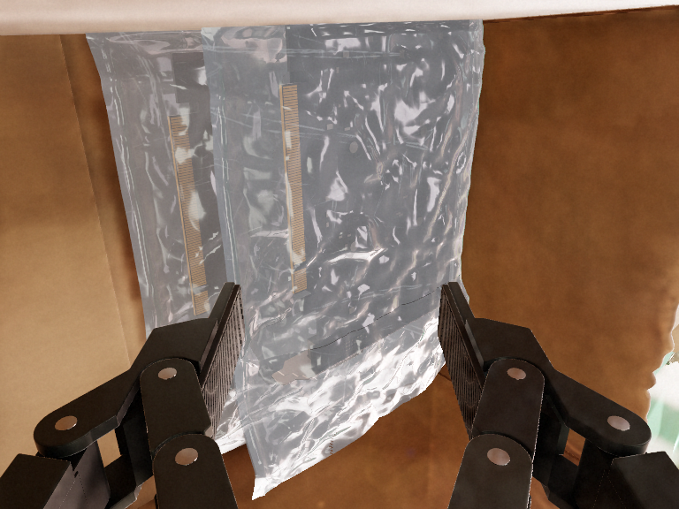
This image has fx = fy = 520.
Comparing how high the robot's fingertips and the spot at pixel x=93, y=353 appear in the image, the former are higher.
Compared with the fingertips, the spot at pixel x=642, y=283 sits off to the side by 13.6 centimetres to the right.
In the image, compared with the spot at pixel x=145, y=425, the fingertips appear higher.
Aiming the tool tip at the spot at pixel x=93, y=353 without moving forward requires 10.3 centimetres to the left and 4.2 centimetres down.
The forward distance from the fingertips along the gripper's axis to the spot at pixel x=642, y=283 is 5.7 centimetres.
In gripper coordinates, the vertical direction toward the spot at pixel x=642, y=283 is down.
